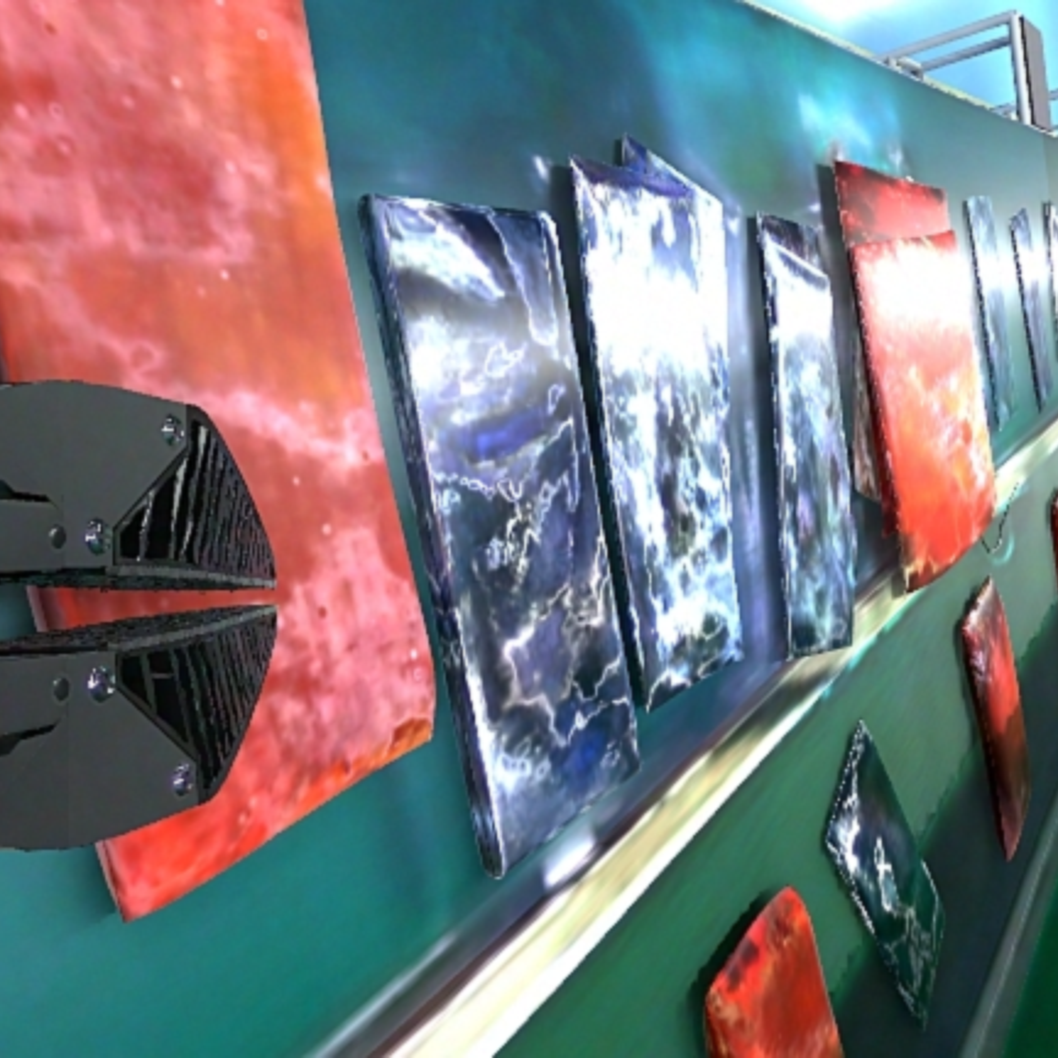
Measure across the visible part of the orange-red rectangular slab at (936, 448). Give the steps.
Actual size ≈ 21.0 cm
Endpoints: (902, 237), (955, 564)
Apparent size = √((955 − 902)² + (564 − 237)²) = 331 px
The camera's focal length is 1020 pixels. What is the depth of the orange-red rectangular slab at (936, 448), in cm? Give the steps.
Distance from the camera = focal length × actual size ÷ apparent size = 1020 × 21.0 ÷ 331 = 64.7 cm
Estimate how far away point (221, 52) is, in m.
0.22
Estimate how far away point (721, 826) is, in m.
0.43
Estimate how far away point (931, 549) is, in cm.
62.1
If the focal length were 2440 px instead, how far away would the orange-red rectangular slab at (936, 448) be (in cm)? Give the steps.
Distance from the camera = focal length × actual size ÷ apparent size = 2440 × 21.0 ÷ 331 = 154.8 cm
